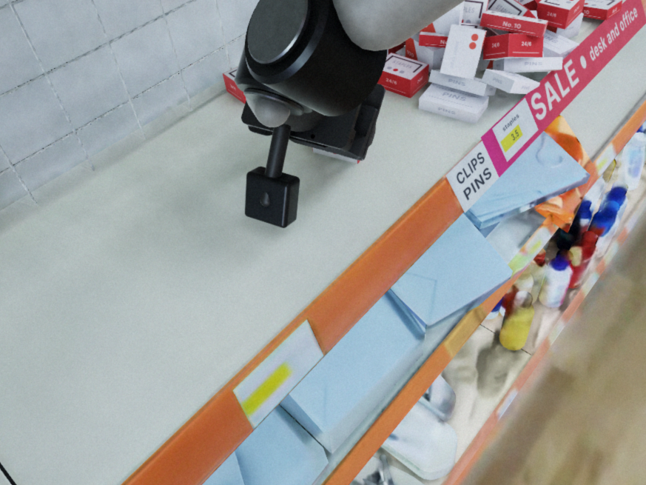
**Question:** Range to the white box at x=462, y=64? Answer in a sentence.
**Answer:** The white box at x=462, y=64 appears at a camera distance of 23.9 inches.

**Question:** Tell me the distance from the camera to point x=470, y=115. Tell me briefly.
**Answer:** Point x=470, y=115 sits 23.7 inches from the camera.

**Question:** Say the depth of point x=367, y=408. Tell me briefly.
**Answer:** The distance between the lens and point x=367, y=408 is 30.2 inches.

**Question:** What is the depth value of point x=433, y=75? Tell me briefly.
**Answer:** The distance from the camera to point x=433, y=75 is 24.9 inches.

